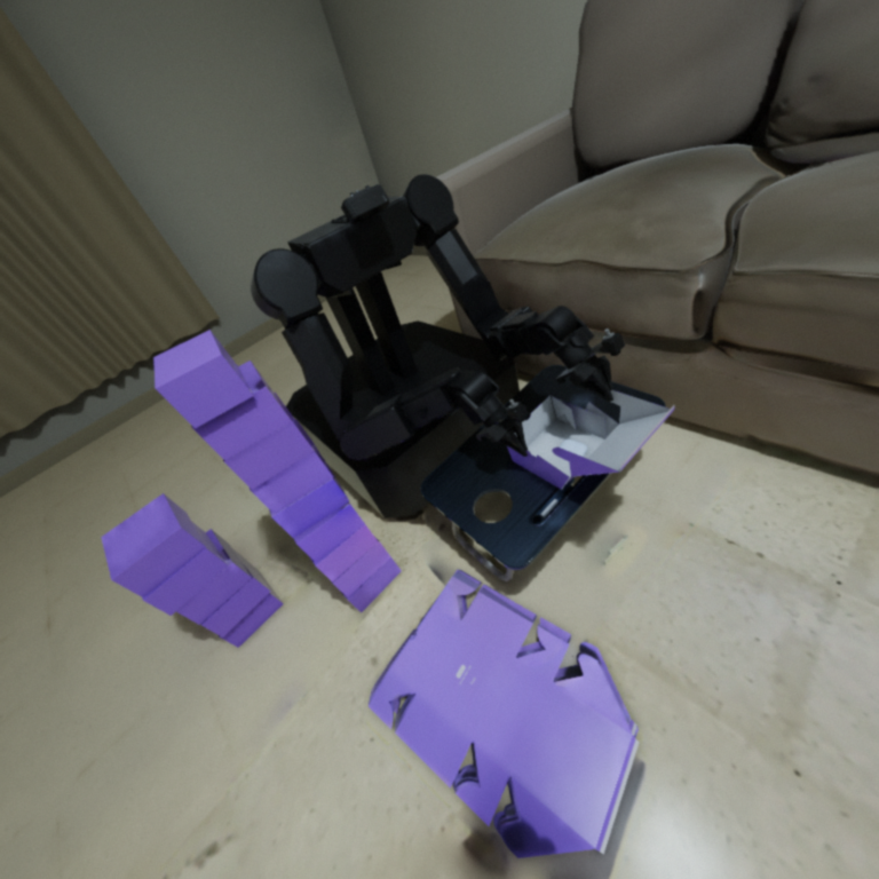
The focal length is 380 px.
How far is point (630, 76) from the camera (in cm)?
110.4
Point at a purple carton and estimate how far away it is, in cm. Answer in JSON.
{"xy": [330, 533], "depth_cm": 79.3}
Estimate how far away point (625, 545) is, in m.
0.886
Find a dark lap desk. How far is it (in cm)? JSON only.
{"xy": [464, 485], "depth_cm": 90.1}
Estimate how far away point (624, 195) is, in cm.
97.4
